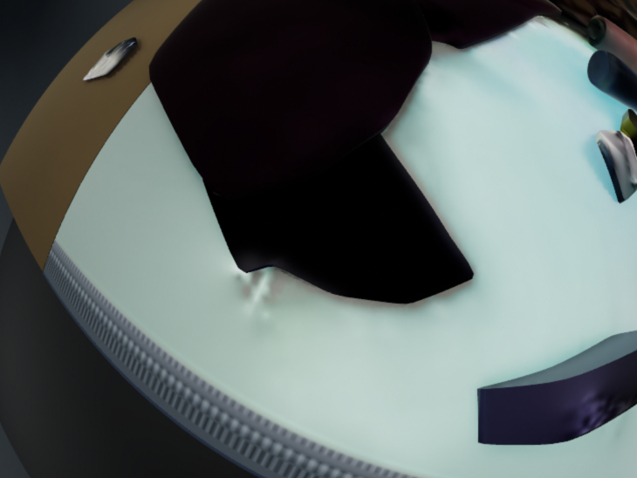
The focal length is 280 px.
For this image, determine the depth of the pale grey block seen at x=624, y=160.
Roughly 110 millimeters.
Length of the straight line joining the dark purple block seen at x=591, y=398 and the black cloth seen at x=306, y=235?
Roughly 160 millimeters.
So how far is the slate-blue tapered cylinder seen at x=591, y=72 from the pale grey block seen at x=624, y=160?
Roughly 116 millimeters.
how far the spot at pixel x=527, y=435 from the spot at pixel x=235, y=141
Roughly 216 millimeters.
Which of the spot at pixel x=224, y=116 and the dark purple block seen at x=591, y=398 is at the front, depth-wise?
The dark purple block seen at x=591, y=398.
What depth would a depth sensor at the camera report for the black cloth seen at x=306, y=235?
Roughly 139 millimeters.
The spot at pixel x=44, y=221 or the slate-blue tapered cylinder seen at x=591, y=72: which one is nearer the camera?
The slate-blue tapered cylinder seen at x=591, y=72.
